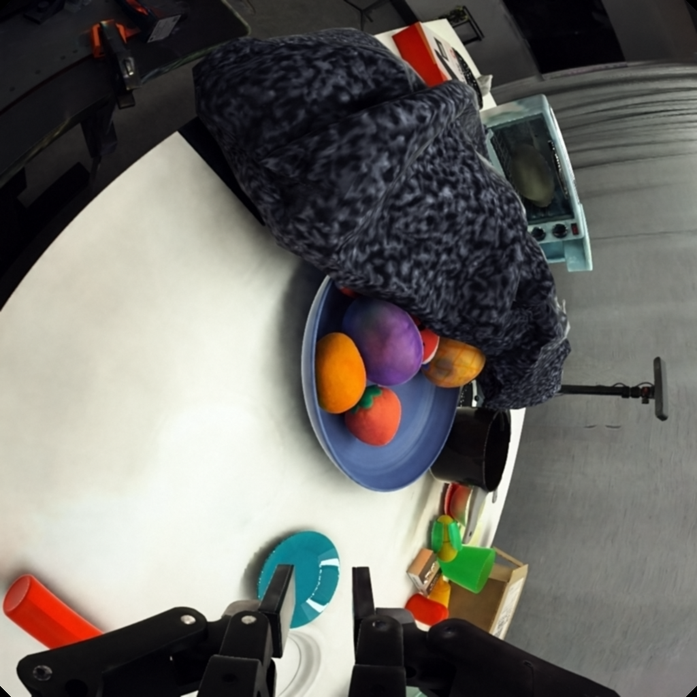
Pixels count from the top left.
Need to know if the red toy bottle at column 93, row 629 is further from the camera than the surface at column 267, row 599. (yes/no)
yes
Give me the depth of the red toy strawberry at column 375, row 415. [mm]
263 millimeters or so.
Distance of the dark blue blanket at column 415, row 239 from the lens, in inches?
It's roughly 9.3 inches from the lens.
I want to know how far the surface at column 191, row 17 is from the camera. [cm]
20.6 centimeters, roughly.
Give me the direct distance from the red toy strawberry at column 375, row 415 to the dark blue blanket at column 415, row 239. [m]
Around 0.140 meters, point to point.
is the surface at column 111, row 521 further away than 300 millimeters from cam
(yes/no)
no
